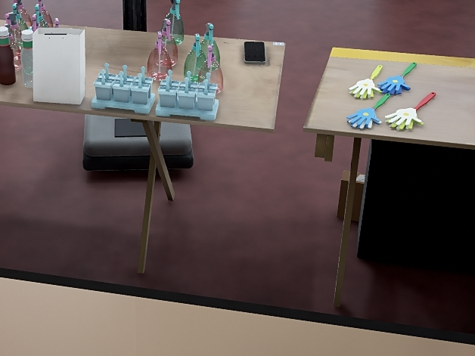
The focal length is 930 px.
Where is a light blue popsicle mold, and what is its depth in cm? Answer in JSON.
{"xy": [138, 108], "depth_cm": 311.5}
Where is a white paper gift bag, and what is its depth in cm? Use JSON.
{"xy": [69, 75], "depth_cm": 315.4}
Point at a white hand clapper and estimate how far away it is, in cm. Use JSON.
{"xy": [411, 117], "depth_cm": 298.3}
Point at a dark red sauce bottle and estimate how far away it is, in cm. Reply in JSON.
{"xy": [6, 67], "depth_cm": 327.5}
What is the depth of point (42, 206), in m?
3.950
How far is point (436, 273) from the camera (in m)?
3.514
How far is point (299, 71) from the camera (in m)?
4.918
